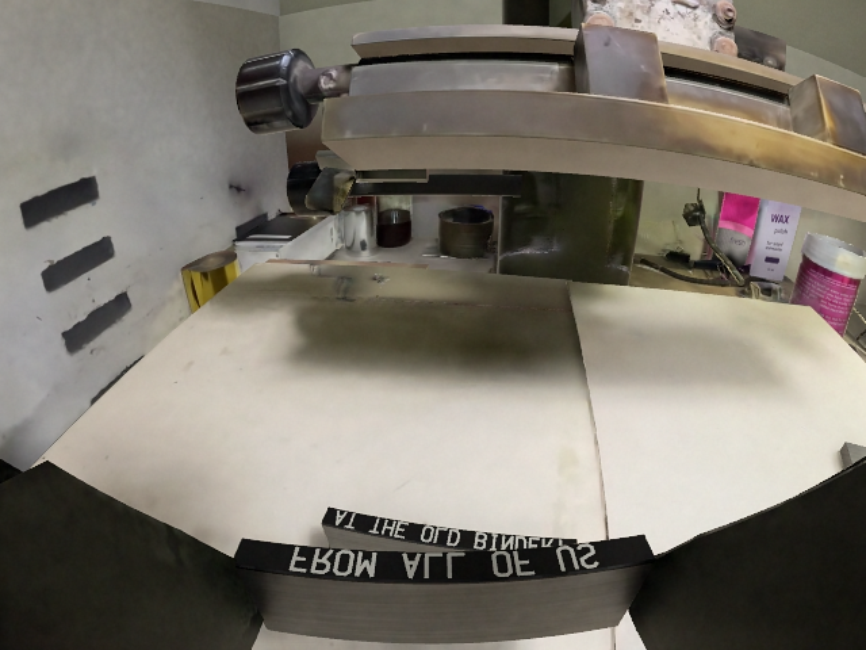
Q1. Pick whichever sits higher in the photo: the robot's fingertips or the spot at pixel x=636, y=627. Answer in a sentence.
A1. In the photo, the robot's fingertips appear higher than the spot at pixel x=636, y=627.

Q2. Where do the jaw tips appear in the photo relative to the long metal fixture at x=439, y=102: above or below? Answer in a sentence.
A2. In the photo, the jaw tips are below the long metal fixture at x=439, y=102.

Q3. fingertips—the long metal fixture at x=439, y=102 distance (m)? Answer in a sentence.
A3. Measured at the fingertips, my distance to the long metal fixture is 0.109 metres.

